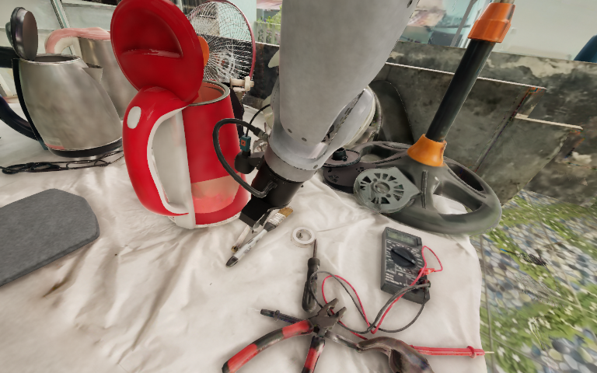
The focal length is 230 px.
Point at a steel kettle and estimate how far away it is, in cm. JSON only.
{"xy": [75, 99], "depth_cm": 51.5}
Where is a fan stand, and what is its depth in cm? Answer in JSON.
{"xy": [472, 192], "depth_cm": 58.2}
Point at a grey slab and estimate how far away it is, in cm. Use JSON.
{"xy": [33, 244], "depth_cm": 35.5}
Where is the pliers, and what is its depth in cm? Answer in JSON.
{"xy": [313, 358], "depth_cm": 27.3}
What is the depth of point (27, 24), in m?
0.46
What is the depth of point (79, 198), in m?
0.44
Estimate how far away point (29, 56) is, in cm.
48.2
